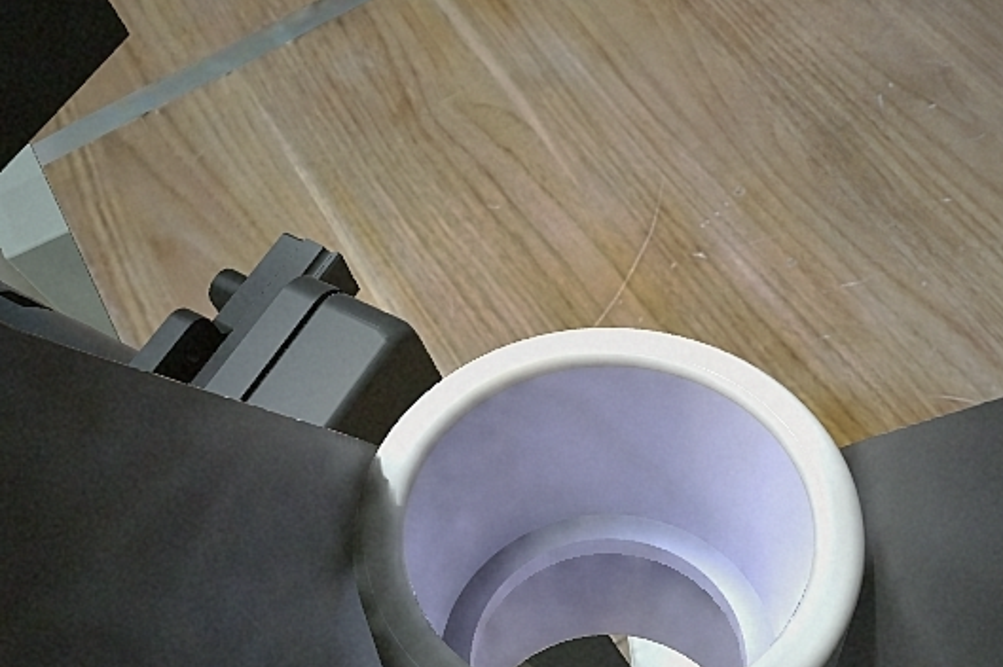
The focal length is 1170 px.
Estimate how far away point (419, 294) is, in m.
0.522
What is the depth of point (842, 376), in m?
0.475
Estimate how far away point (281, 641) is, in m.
0.062
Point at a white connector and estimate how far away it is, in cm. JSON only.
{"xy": [662, 476], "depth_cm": 9.5}
